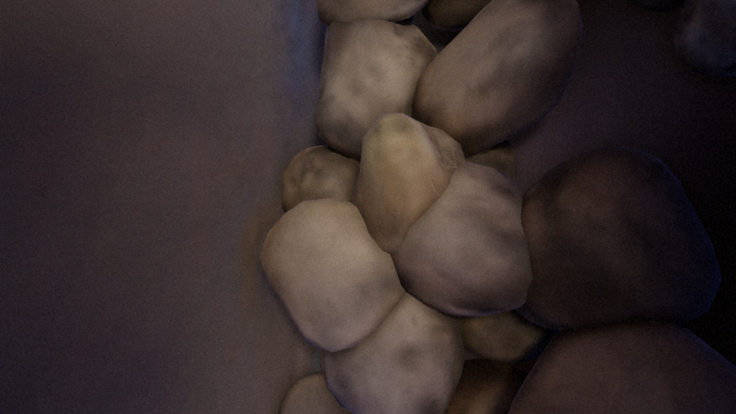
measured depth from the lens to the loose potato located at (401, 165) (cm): 15.6
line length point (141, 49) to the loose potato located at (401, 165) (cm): 8.7
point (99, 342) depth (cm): 14.6
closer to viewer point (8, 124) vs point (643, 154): point (8, 124)
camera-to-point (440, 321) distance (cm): 17.3
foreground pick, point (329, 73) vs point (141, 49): point (141, 49)
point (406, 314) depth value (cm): 17.4
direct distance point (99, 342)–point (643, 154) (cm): 16.7
